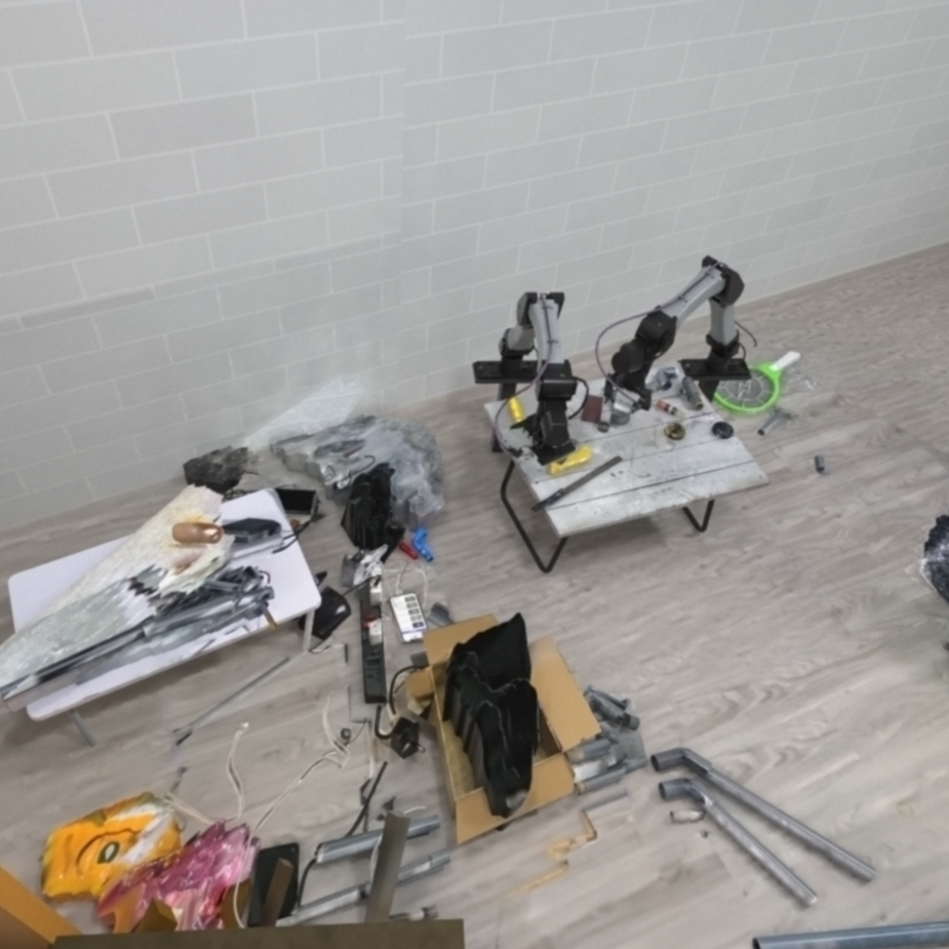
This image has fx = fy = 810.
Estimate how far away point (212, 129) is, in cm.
173.7
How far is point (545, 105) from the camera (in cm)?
209.0
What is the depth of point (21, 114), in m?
1.547
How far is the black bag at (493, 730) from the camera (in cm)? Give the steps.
Real size ≈ 43.9 cm
Endpoints: (477, 632), (508, 817)
Size in pixels = √((508 - 477)² + (817 - 632)²) = 188 px
Depth = focal length · real size / size in pixels = 810 · 43.9 / 188 = 189.1 cm
